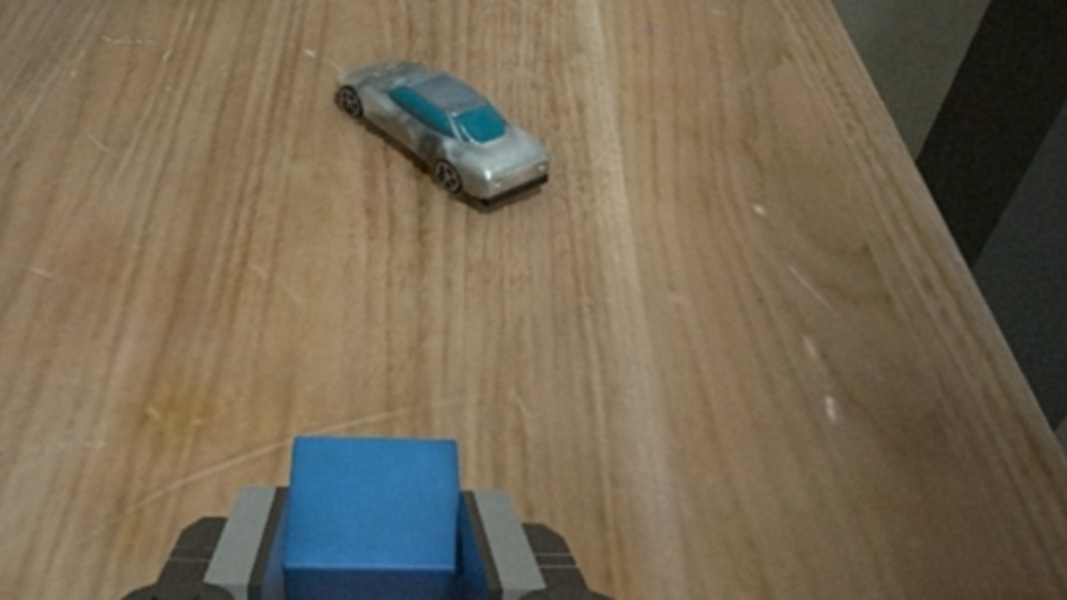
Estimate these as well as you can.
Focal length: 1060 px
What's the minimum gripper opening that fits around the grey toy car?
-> 2.9 centimetres
